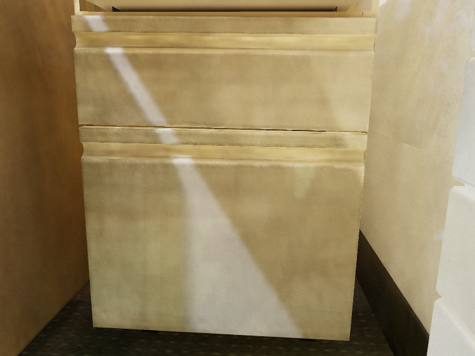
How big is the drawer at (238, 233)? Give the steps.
Real size ≈ 38.5 cm
Edges: (86, 230), (358, 236)
Size in the image = √((358 - 86)² + (236 - 230)²) = 272 px
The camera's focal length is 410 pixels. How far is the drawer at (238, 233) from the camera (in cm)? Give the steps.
Depth = focal length × real size / size in the image = 410 × 38.5 / 272 = 58.0 cm
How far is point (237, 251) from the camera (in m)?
0.58
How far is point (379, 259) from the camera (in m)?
0.82
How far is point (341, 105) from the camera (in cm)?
52.3
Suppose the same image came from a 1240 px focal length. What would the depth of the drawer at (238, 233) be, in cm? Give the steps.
Depth = focal length × real size / size in the image = 1240 × 38.5 / 272 = 175.5 cm
